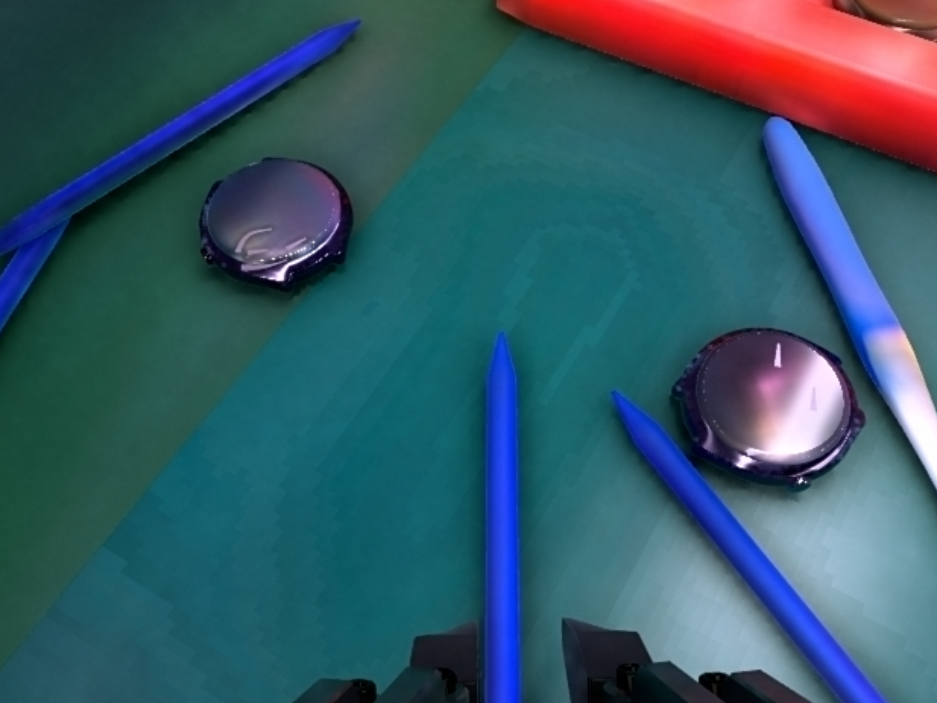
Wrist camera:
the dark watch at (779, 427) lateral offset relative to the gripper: 2.8 inches to the right.
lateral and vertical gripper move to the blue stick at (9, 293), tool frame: 6.0 inches to the left, then 3.2 inches up.
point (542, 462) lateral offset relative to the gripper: 0.3 inches to the right.
